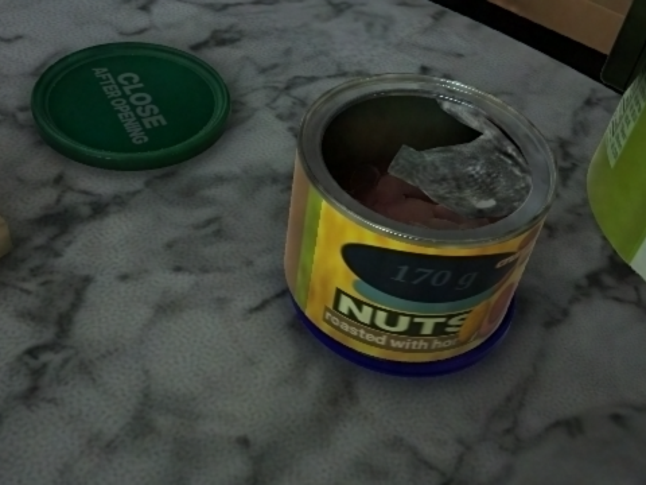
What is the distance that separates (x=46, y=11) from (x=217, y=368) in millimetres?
237

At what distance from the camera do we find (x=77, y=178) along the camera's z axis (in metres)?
0.336

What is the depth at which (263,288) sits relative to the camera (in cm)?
30.5

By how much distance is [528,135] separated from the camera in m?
0.280

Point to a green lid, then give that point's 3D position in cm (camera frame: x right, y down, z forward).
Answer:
(166,94), at (-7.1, -6.7, 37.4)

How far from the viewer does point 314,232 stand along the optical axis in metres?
0.258

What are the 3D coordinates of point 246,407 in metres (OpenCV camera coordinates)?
(-0.025, 0.054, 0.269)

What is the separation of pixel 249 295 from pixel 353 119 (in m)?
0.075

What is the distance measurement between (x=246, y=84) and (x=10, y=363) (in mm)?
181

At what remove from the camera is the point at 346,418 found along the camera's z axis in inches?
10.64

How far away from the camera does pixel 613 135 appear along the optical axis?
0.679ft

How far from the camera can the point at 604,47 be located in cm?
56.3

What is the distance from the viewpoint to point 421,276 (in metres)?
0.246

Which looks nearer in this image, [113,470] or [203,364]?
[113,470]

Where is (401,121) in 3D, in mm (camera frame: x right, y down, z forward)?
(30, -45, 308)

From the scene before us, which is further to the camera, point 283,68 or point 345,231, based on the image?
point 283,68

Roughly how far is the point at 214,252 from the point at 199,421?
0.074m

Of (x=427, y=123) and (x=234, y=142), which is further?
(x=234, y=142)
